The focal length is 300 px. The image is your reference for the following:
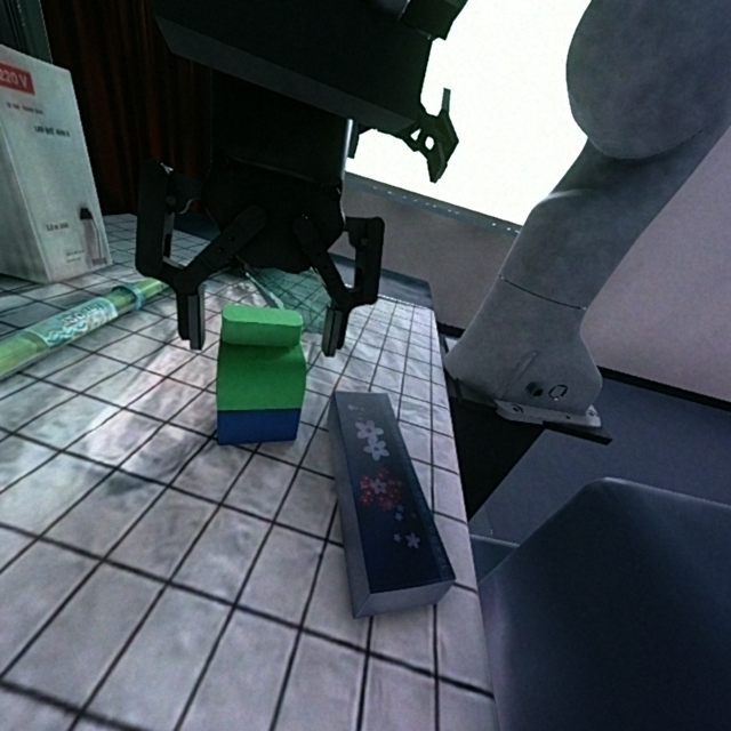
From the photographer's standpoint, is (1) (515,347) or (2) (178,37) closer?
(2) (178,37)

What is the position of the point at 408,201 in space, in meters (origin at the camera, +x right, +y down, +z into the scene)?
(0.272, -1.042, 1.882)

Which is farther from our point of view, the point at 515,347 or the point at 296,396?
the point at 515,347

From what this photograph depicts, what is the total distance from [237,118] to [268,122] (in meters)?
0.016

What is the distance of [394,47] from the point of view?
0.108 metres

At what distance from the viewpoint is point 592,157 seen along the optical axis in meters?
0.320

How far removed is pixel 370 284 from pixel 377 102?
109mm

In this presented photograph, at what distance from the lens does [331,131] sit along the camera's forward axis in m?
0.151

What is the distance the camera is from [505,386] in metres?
0.365

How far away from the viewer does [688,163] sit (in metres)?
0.283

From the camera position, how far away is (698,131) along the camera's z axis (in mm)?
256

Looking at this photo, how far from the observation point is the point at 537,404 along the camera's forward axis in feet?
1.280

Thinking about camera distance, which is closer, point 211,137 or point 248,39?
point 248,39

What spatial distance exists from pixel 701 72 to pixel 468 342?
10.84 inches

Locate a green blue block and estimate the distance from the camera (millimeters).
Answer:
[276,382], 219 millimeters

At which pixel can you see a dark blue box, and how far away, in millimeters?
(367, 431), 240 millimeters

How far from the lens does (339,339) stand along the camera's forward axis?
230 millimetres

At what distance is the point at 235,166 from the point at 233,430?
17.7cm

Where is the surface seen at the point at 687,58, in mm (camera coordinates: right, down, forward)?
(203, -194, 187)
